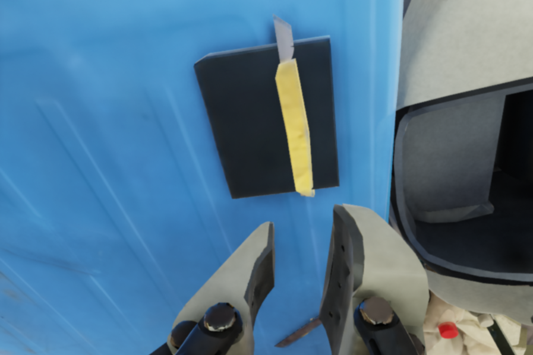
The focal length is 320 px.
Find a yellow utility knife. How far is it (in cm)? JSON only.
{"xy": [295, 119], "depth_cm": 12.8}
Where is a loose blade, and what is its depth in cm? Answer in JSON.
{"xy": [301, 330], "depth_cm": 23.9}
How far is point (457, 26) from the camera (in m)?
0.270
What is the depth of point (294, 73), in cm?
11.7
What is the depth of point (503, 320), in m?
0.929
